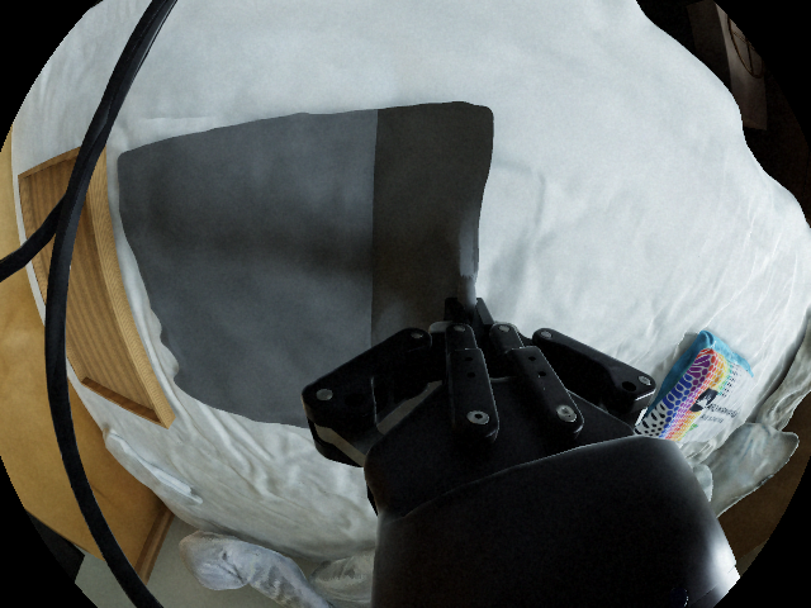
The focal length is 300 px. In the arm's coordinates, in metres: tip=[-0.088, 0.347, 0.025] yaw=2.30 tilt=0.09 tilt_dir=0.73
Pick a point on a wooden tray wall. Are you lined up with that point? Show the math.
Wooden tray wall: pixel (110, 276)
Spot straight below the gripper: (452, 275)
Offset right in the picture ≈ -0.338 m
Offset up in the picture ≈ 0.011 m
Picture right, in the arm's axes = (cos(yaw), sin(yaw)) = (cos(2.30), sin(2.30)) = (-0.666, 0.746)
Picture up, in the arm's axes = (-sin(yaw), cos(yaw)) = (-0.746, -0.666)
Move = offset right · picture right + offset up · picture up = -0.338 · (-0.666, 0.746) + 0.011 · (-0.746, -0.666) = (0.217, -0.259) m
Goal = tip + move = (-0.088, 0.347) + (0.217, -0.259) = (0.129, 0.088) m
Distance to move = √(0.217² + (-0.259)²) = 0.338 m
Lined up (within 0.02 m)? 0.338 ≥ 0.02, so no
